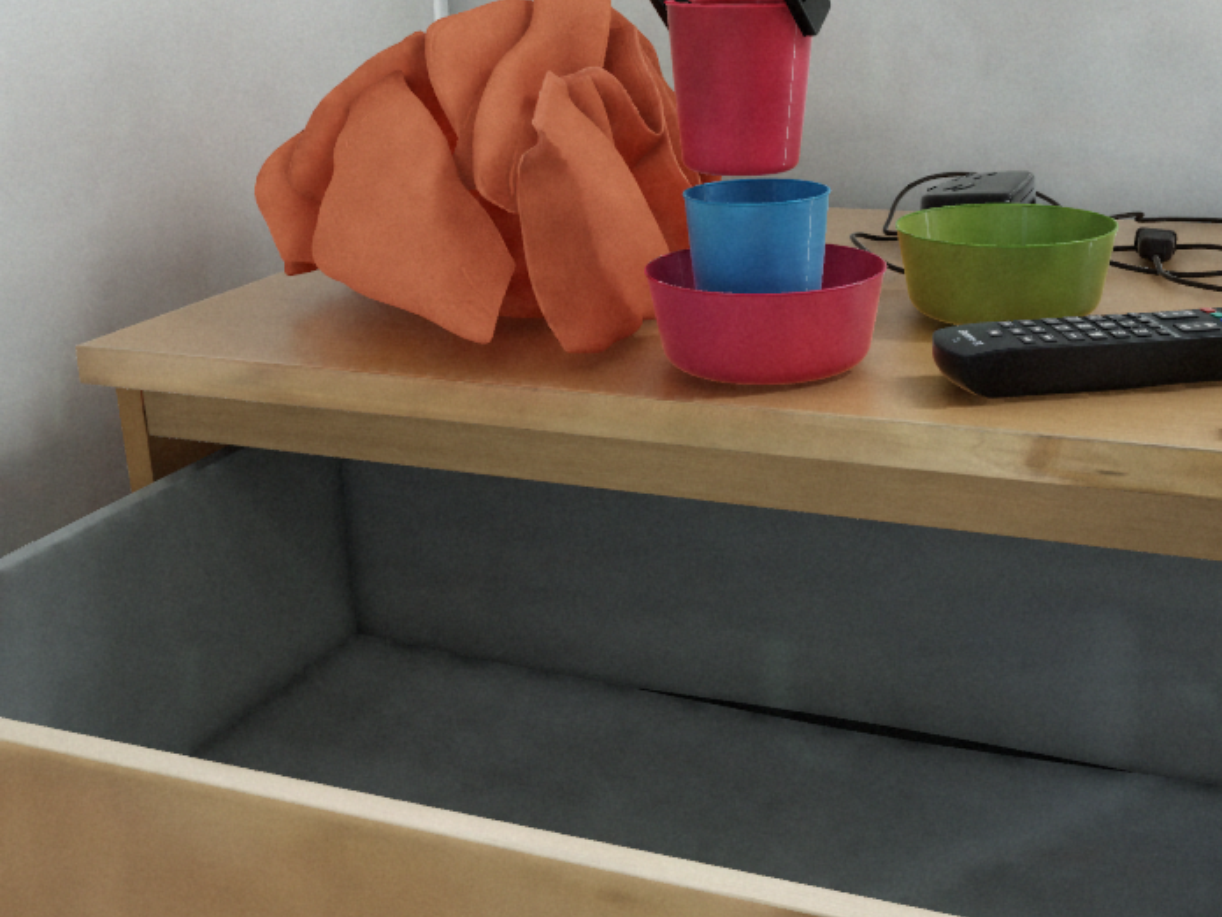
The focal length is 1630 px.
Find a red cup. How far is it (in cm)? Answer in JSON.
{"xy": [741, 113], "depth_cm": 75.7}
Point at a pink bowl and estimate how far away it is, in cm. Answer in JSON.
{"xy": [759, 345], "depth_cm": 75.0}
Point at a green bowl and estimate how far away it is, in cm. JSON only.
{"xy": [982, 281], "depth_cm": 83.2}
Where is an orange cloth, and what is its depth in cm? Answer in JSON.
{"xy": [578, 113], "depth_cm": 94.1}
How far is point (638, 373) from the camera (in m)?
0.795
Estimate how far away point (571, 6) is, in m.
1.014
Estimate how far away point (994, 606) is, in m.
0.891
